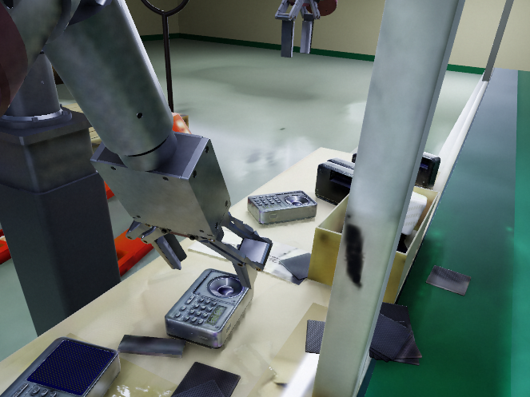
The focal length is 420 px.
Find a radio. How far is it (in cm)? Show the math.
Pixel: (286, 208)
Edges: (249, 211), (317, 203)
Span in the image = sqrt((317 - 249)**2 + (211 - 203)**2) = 68 px
True span ~ 12.0 cm
Distance from the camera = focal length * true span / span in the image = 420 * 12.0 / 68 = 74.1 cm
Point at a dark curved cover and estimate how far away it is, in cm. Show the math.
Pixel: (175, 345)
Edges: (120, 343), (183, 349)
Span in the image = sqrt((183 - 120)**2 + (349 - 343)**2) = 63 px
True span ~ 7.0 cm
Distance from the camera = focal length * true span / span in the image = 420 * 7.0 / 63 = 46.7 cm
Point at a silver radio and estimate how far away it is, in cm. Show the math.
Pixel: (223, 299)
Edges: (183, 293), (235, 325)
Span in the image = sqrt((235 - 183)**2 + (325 - 293)**2) = 61 px
True span ~ 7.3 cm
Distance from the camera = focal length * true span / span in the image = 420 * 7.3 / 61 = 50.3 cm
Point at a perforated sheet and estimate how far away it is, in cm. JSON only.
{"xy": [445, 275], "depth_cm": 61.1}
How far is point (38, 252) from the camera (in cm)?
83.3
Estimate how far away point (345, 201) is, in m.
0.63
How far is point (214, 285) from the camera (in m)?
0.52
